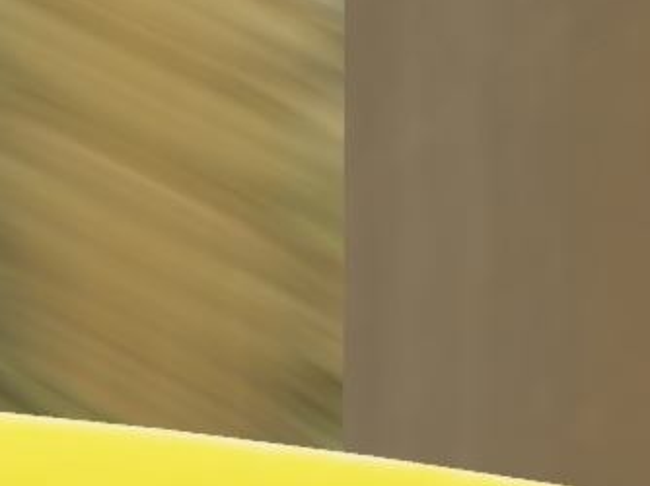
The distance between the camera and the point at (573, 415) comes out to 773 mm.
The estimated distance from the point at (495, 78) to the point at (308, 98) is 36 mm.
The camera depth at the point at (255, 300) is 738 mm.
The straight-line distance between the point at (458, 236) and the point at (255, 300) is 39 mm.
